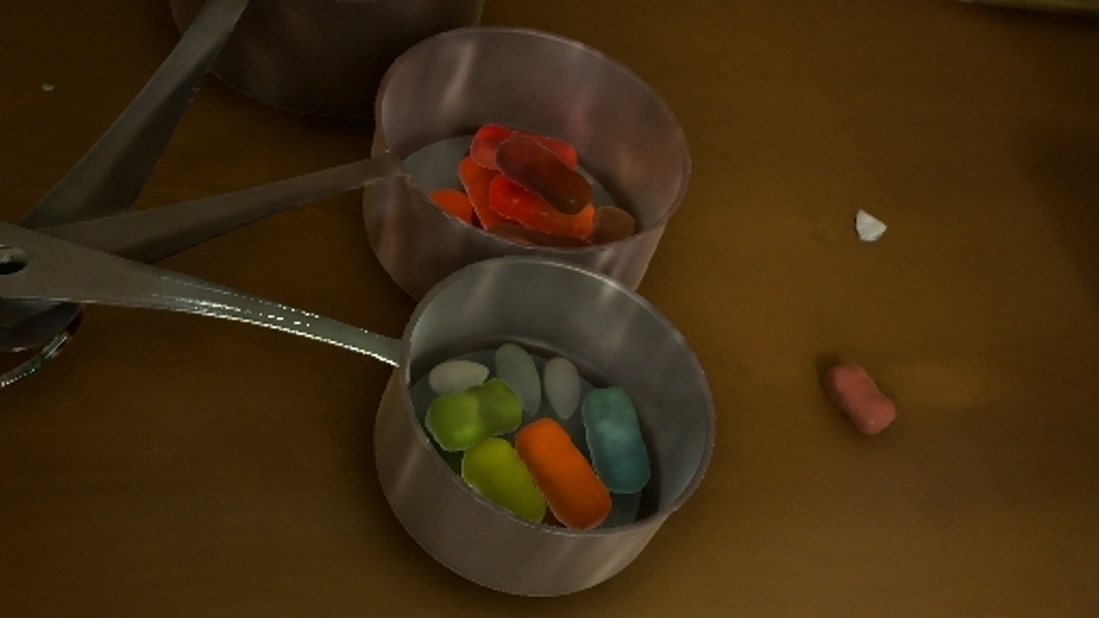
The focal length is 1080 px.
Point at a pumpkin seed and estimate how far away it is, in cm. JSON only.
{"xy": [567, 380], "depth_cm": 23.0}
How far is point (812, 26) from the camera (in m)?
0.349
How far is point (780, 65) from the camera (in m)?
0.331
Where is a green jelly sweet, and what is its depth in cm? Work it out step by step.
Pixel: (447, 417)
Edge pixels: (430, 431), (519, 397)
Apparent size = √((519 - 430)² + (431 - 397)²) = 95 px
Physical size ≈ 1.9 cm
Distance from the camera = focal length · physical size / apparent size = 1080 · 1.9 / 95 = 21.6 cm
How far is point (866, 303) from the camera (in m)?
0.275
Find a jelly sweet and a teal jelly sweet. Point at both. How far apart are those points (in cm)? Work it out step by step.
Jelly sweet: at (524, 159), depth ≈ 23.8 cm
Teal jelly sweet: at (610, 440), depth ≈ 21.7 cm
Difference in the image plane ≈ 6.2 cm
Depth difference = 23.8 - 21.7 = 2.1 cm
Total distance = √(difference in the image plane² + depth difference²) = √(6.2² + 2.1²) = 6.5 cm
